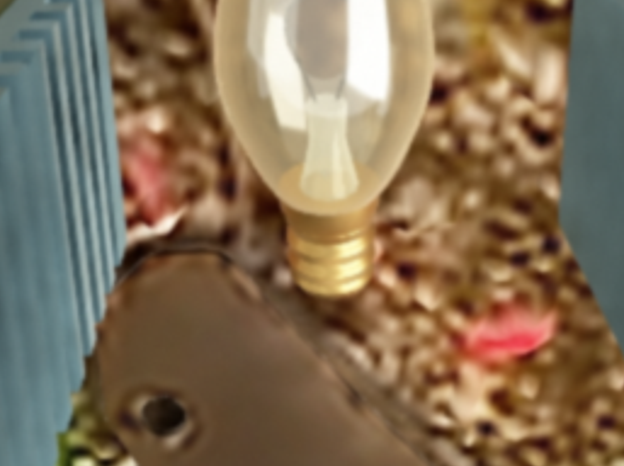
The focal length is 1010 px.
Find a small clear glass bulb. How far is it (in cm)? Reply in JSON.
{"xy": [309, 37], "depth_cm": 8.6}
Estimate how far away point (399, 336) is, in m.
0.12
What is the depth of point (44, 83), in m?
0.06
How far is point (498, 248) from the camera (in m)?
0.12
